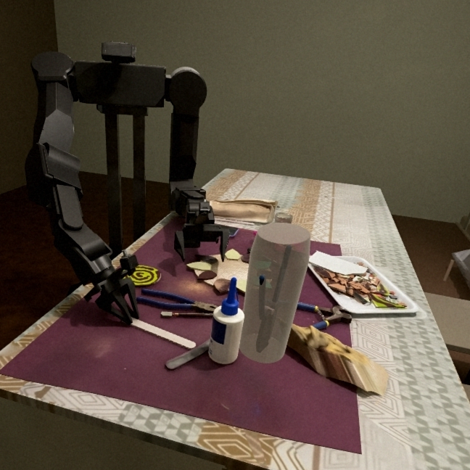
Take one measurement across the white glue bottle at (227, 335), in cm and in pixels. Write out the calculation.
Actual size: about 5.6 cm
Opposite edges: (210, 333), (240, 337)
Size in pixels = sqrt((240 - 210)^2 + (337 - 333)^2) = 30 px
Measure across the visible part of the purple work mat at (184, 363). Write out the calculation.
Actual size: about 60.1 cm
Opposite edges: (43, 332), (357, 403)
Size in pixels = sqrt((357 - 43)^2 + (403 - 332)^2) = 322 px
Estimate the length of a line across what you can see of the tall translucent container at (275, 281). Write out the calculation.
Actual size: about 26.4 cm
Opposite edges: (262, 362), (285, 222)
Size in pixels = sqrt((285 - 262)^2 + (362 - 222)^2) = 142 px
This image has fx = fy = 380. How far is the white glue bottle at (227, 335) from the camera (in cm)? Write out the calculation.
Distance = focal length * actual size / size in pixels = 380 * 5.6 / 30 = 70.9 cm
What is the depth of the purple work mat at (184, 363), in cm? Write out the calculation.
Distance = focal length * actual size / size in pixels = 380 * 60.1 / 322 = 70.9 cm
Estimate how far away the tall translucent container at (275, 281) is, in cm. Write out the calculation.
Distance = focal length * actual size / size in pixels = 380 * 26.4 / 142 = 70.6 cm
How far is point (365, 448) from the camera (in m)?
0.575
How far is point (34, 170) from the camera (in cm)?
91.1
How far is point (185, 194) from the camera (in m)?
1.214
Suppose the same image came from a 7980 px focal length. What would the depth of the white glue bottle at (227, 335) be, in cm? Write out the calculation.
Distance = focal length * actual size / size in pixels = 7980 * 5.6 / 30 = 1489.6 cm
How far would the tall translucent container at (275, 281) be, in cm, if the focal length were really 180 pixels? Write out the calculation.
Distance = focal length * actual size / size in pixels = 180 * 26.4 / 142 = 33.5 cm
